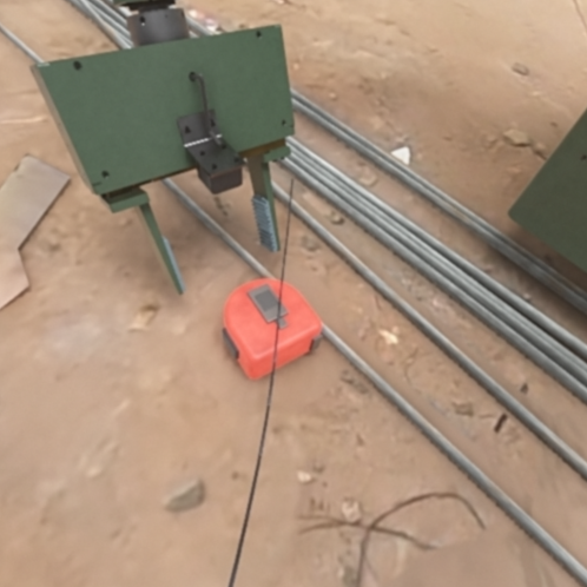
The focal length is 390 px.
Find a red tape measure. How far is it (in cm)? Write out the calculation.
Pixel: (252, 297)
Opposite edges: (245, 372), (253, 280)
Size in pixels = √((253 − 245)² + (372 − 280)²) = 92 px
True size ≈ 7.3 cm
Distance = focal length × true size / size in pixels = 390 × 7.3 / 92 = 30.9 cm
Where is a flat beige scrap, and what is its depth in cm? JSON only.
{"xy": [8, 215], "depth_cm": 36.1}
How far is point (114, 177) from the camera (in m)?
0.245
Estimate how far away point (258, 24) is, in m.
0.638
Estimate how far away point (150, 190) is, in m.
0.412
